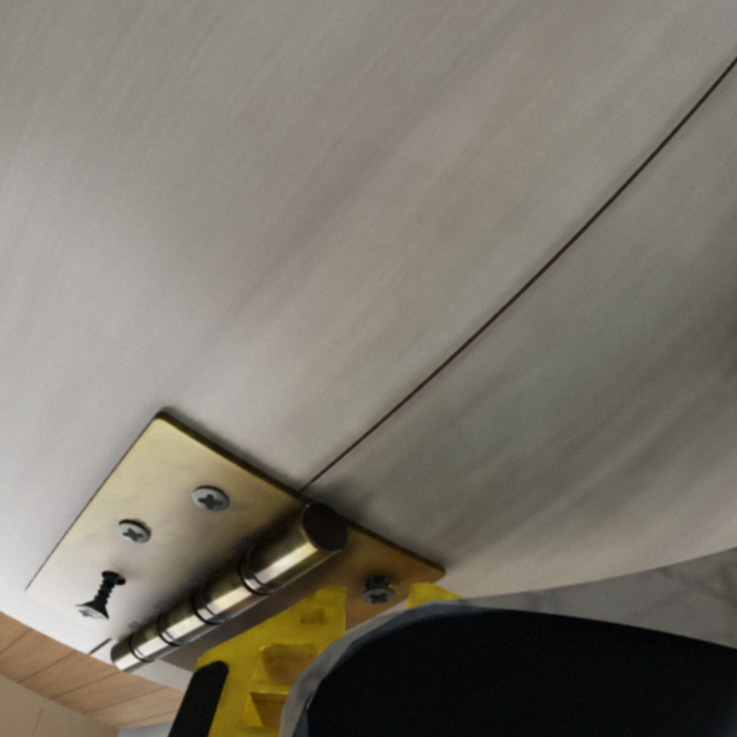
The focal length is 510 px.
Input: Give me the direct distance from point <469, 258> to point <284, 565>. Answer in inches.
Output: approx. 2.6 inches
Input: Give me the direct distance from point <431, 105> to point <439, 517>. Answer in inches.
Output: approx. 3.2 inches
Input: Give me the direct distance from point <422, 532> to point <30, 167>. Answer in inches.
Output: approx. 4.0 inches
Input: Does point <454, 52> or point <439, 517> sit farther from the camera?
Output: point <439, 517>
